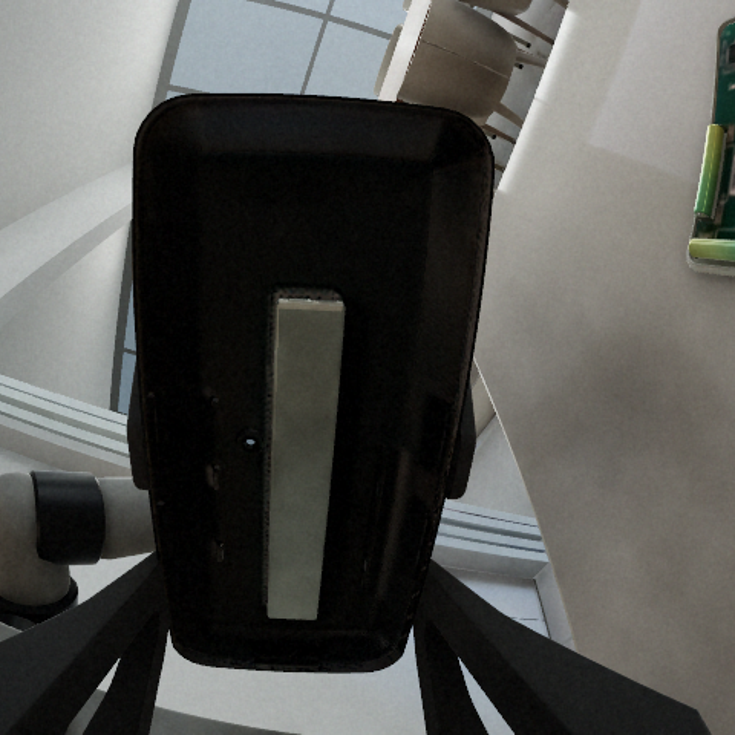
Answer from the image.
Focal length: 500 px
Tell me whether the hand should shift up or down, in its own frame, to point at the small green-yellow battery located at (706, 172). Up.
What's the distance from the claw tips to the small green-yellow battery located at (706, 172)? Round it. Approximately 21 centimeters.
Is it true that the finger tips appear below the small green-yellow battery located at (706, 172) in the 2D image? Yes.
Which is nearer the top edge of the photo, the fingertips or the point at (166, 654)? The fingertips.
